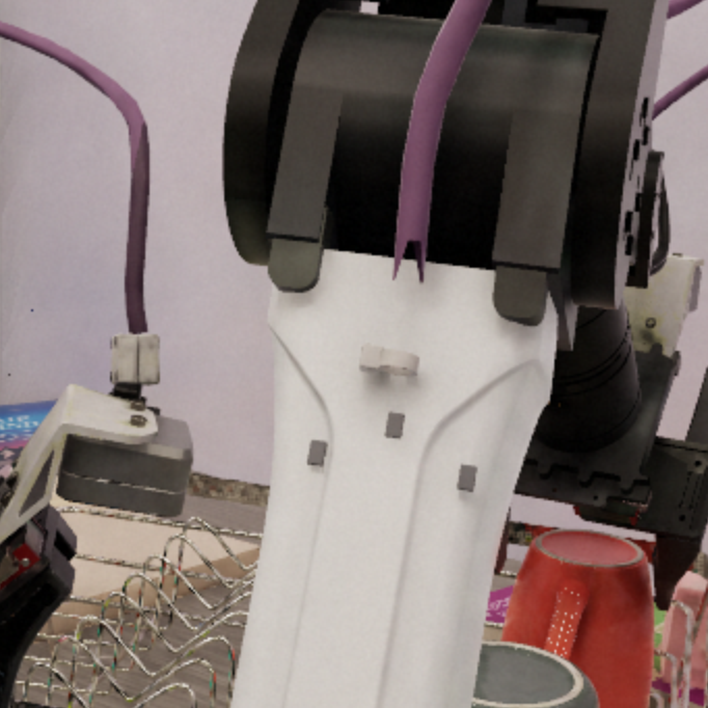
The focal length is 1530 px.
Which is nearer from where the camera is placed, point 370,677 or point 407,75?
point 370,677

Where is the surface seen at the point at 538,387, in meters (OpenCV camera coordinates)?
(0.042, 0.008, 0.345)

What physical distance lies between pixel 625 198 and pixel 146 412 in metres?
0.230

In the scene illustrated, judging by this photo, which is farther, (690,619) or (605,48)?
(690,619)

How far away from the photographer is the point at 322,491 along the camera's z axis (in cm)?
32.6

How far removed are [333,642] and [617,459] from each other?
0.414 m

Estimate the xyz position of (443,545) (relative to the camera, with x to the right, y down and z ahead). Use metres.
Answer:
(0.019, 0.040, 0.319)

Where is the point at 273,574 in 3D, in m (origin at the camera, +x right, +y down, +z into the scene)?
(-0.017, 0.047, 0.324)

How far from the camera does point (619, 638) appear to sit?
75.9 centimetres

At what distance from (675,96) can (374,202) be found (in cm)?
46.2

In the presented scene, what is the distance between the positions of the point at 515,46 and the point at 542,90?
0.015m

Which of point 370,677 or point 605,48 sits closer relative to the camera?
point 370,677

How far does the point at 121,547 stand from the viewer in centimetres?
106.7

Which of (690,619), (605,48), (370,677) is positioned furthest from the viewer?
(690,619)

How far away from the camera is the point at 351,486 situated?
323 millimetres

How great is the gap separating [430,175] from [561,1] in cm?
5.7

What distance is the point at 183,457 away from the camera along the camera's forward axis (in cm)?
49.9

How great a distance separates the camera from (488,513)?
330mm

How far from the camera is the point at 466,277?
33.2 cm

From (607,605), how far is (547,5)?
46.2cm

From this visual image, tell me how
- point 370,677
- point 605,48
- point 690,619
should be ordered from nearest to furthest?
1. point 370,677
2. point 605,48
3. point 690,619

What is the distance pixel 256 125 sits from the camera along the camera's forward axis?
0.347 metres

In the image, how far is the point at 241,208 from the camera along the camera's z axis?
355 millimetres
